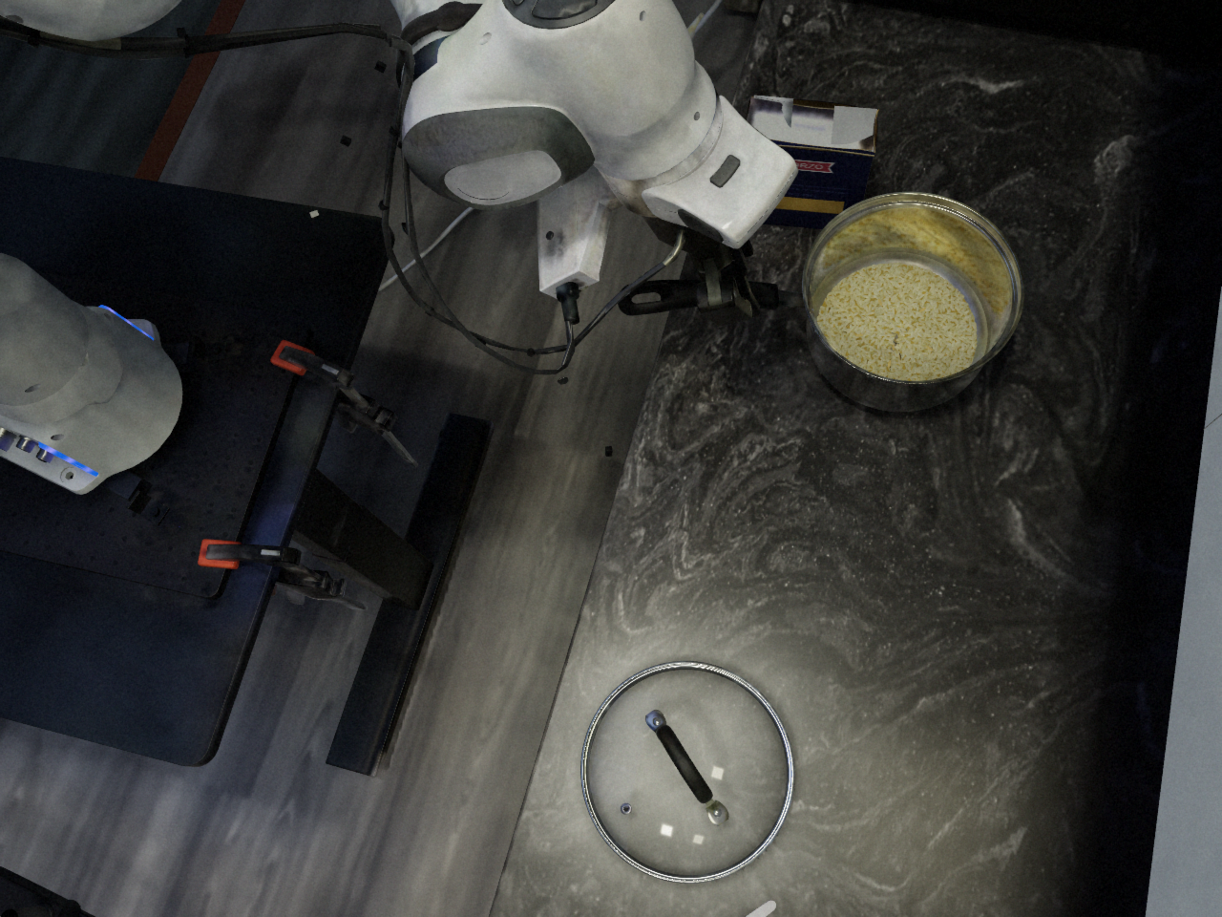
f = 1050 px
How wide does the silver pot at (930, 232) measure? Approximately 0.184 meters
Before I do anything, I need to know how wide the glass lid is. Approximately 0.167 meters
Which one is closer to the lens, the glass lid or the silver pot at (930, 232), in this image? The glass lid
